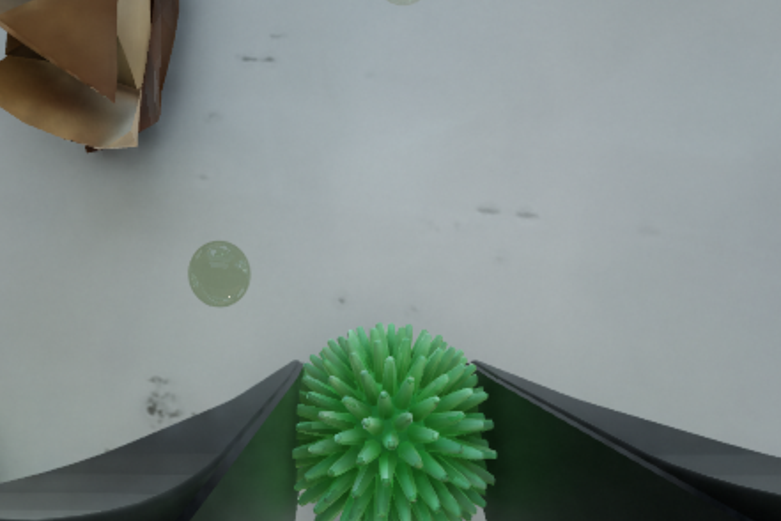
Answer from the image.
the glass gem at (227, 277) distance to camera (centimetres): 15.3
distance between the green spiky ball at (372, 466) and the glass gem at (227, 277) (centimetres): 8.2
distance from camera to the green spiky ball (centimetres): 8.6
